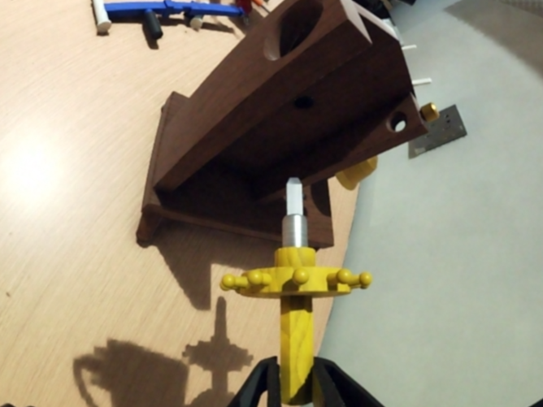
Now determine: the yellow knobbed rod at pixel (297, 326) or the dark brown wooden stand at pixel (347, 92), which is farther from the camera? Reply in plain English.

The dark brown wooden stand, by depth.

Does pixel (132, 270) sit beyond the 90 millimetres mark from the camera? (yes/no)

yes

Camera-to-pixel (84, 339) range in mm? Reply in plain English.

Approximately 131 millimetres.

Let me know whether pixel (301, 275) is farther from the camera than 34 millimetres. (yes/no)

yes

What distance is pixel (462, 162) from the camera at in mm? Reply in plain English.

It's about 287 millimetres away.

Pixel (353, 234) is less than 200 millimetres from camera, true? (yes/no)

no

